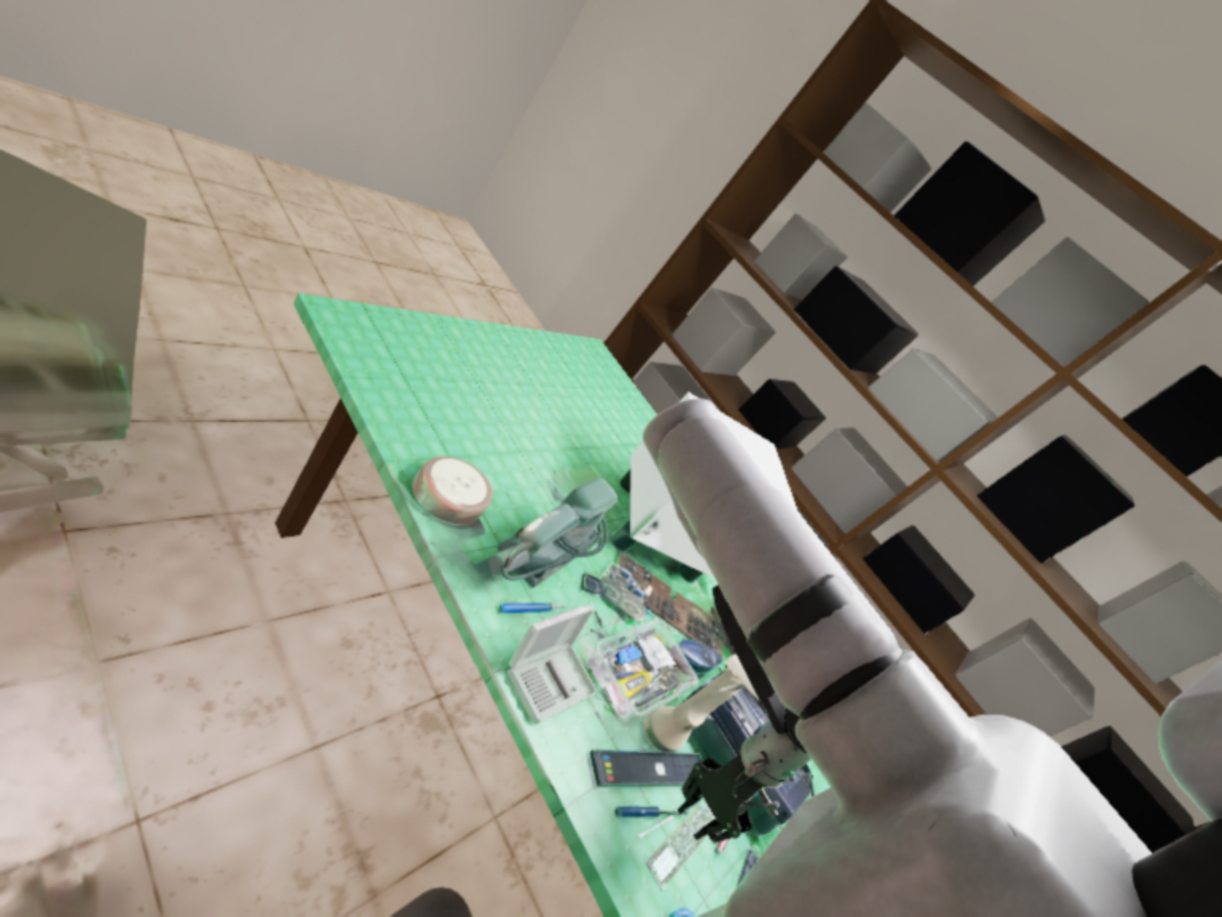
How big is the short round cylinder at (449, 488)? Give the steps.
Real size ≈ 12.0 cm
Edge pixels: (421, 467), (483, 513)
Apparent size = √((483 - 421)² + (513 - 467)²) = 77 px
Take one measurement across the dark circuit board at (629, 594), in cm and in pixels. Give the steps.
Real size ≈ 9.4 cm
Edge pixels: (603, 574), (645, 607)
Apparent size = √((645 - 603)² + (607 - 574)²) = 53 px
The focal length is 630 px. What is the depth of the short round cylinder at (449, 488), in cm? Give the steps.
Depth = focal length × real size / apparent size = 630 × 12.0 / 77 = 98.2 cm
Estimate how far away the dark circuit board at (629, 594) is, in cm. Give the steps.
Depth = focal length × real size / apparent size = 630 × 9.4 / 53 = 111.7 cm
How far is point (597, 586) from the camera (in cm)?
109.0
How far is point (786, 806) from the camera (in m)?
0.922
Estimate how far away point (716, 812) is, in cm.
75.1
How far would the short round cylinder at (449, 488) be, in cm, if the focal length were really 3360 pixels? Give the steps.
Depth = focal length × real size / apparent size = 3360 × 12.0 / 77 = 523.6 cm
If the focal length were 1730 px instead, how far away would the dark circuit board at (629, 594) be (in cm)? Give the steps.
Depth = focal length × real size / apparent size = 1730 × 9.4 / 53 = 306.8 cm
